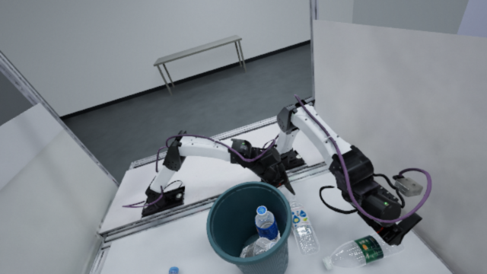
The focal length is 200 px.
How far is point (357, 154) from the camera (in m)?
0.462
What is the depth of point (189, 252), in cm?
73.9
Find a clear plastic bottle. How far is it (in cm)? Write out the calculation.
Location: (300, 224)
Edge pixels: (293, 230), (311, 224)
Span in the image = √((311 − 293)² + (230 − 224)²) = 19 px
Real span ≈ 6.3 cm
Distance from the camera = focal length × real span ÷ span in the image = 200 × 6.3 ÷ 19 = 66.3 cm
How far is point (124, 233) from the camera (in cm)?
89.4
